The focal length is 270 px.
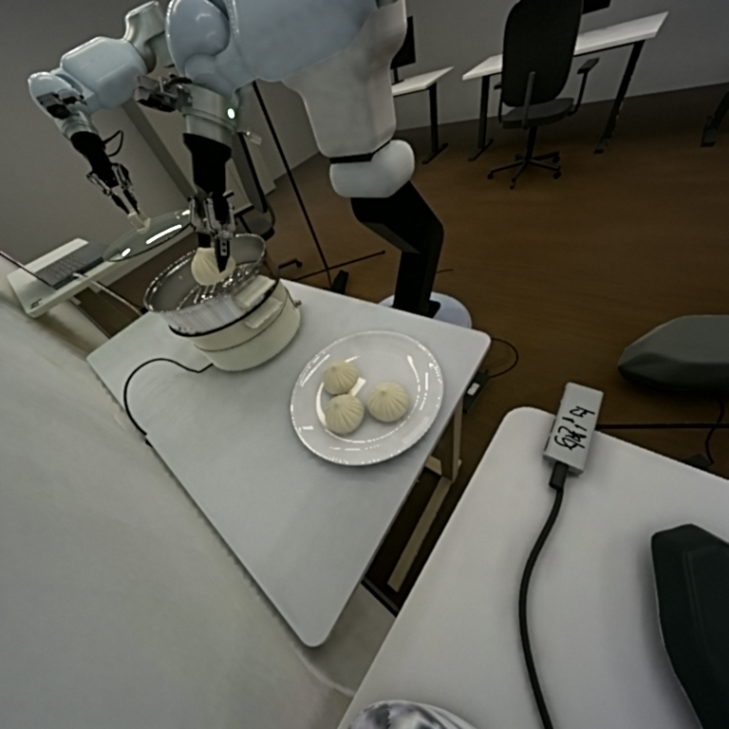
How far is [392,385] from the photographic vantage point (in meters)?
0.499

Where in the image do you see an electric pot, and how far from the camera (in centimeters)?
(278, 334), 67.5 centimeters

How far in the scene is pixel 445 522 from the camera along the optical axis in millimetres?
1028

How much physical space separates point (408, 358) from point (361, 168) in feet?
1.976

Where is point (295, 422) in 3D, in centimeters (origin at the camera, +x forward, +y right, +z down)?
(52.8, -13.6, 11.5)

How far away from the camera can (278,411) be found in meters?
0.588

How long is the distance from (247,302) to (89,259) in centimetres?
101.5

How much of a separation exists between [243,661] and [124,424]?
2.069 feet

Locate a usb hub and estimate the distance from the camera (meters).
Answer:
(573, 414), 0.241 meters

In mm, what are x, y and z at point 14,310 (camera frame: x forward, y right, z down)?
(910, -1189, -182)

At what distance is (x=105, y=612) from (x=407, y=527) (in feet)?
3.312

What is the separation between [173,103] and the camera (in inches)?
14.75

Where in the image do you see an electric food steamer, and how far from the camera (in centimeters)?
[211,338], 60.0 centimeters

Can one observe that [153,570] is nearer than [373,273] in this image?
Yes

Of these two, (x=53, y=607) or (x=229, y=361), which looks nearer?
(x=53, y=607)

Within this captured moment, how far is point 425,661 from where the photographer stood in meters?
0.179

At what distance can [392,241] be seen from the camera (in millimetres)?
1110

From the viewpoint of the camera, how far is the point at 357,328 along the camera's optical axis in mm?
691

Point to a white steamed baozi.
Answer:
(206, 264)

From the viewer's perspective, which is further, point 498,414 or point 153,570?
point 498,414

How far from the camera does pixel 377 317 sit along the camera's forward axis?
69.9cm
